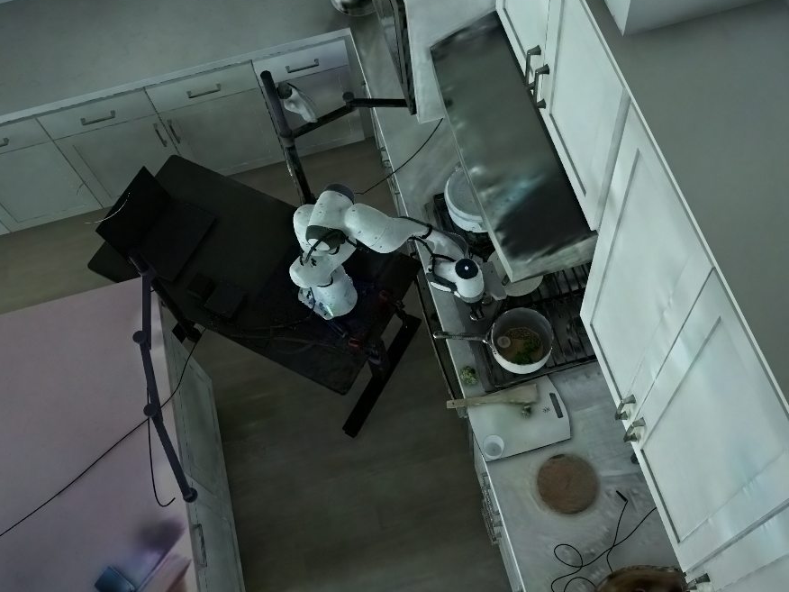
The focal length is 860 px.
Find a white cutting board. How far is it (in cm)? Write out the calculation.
Position in the image: (557, 429)
Endpoints: (473, 434), (564, 404)
Size in the image = √((564 − 473)² + (434 − 404)²) = 96 px
Physical size ≈ 31.2 cm
Depth = focal length × physical size / size in the image = 860 × 31.2 / 96 = 279.5 cm
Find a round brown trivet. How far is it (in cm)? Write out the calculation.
Position in the image: (558, 489)
Endpoints: (536, 484), (597, 484)
Size in the image = 597 − 536 = 61 px
Physical size ≈ 18.7 cm
Depth = focal length × physical size / size in the image = 860 × 18.7 / 61 = 263.6 cm
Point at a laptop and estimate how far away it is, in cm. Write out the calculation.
Position in the image: (143, 197)
Endpoints: (117, 200), (193, 254)
Size in the image = √((193 − 117)² + (254 − 200)²) = 93 px
Physical size ≈ 35.2 cm
Depth = focal length × physical size / size in the image = 860 × 35.2 / 93 = 325.5 cm
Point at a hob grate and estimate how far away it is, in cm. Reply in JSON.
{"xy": [492, 378], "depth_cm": 284.9}
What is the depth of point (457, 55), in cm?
242.9
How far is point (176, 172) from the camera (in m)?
3.615
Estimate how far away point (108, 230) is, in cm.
329.8
